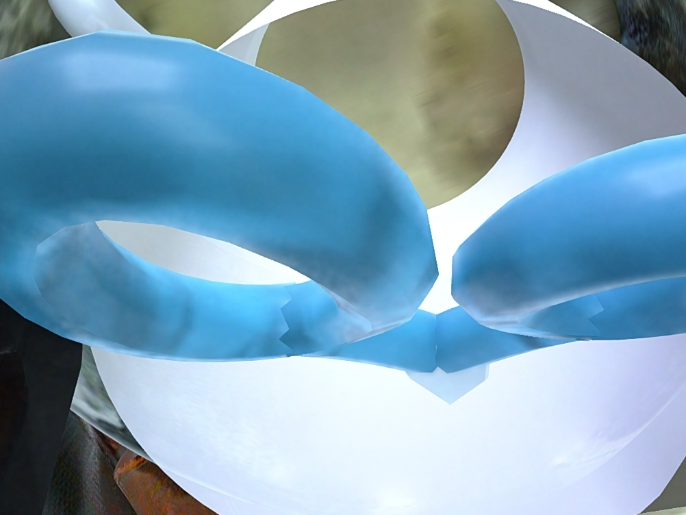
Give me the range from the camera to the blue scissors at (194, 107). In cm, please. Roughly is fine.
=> 4 centimeters from the camera.
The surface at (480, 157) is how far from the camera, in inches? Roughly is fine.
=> It's about 14 inches away.
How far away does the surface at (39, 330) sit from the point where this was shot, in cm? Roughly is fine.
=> Its depth is about 7 centimeters.
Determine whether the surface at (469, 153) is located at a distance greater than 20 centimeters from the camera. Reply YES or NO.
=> YES
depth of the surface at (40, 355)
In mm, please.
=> 74 millimeters or so.
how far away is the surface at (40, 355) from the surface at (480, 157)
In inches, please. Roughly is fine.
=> Roughly 12 inches in a straight line.
